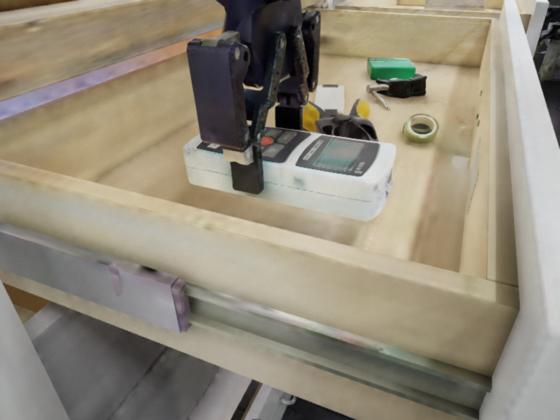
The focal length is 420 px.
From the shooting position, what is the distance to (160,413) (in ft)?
1.56

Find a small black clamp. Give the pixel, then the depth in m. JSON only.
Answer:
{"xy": [411, 90], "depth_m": 0.595}

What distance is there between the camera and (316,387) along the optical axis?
221 millimetres

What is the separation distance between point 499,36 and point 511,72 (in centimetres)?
26.9

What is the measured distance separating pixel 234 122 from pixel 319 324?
116 mm

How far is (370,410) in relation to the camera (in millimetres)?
212

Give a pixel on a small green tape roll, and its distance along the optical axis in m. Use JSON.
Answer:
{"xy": [424, 139], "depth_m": 0.456}

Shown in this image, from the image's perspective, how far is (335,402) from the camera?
0.22m

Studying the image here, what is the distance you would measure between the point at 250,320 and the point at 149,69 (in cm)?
32.6

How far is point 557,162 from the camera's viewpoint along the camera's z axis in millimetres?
201

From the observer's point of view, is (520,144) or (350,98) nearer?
(520,144)

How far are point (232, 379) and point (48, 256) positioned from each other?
485mm

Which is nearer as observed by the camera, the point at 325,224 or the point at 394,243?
the point at 394,243

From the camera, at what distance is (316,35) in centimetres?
31.7

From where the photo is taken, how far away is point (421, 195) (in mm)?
371

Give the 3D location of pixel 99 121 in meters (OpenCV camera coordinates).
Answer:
(-0.167, -0.082, 0.390)

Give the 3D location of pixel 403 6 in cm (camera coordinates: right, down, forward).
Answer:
(40.8, -67.0, 138.6)

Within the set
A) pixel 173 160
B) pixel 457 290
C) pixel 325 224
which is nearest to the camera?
pixel 457 290

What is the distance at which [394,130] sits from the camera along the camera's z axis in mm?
496
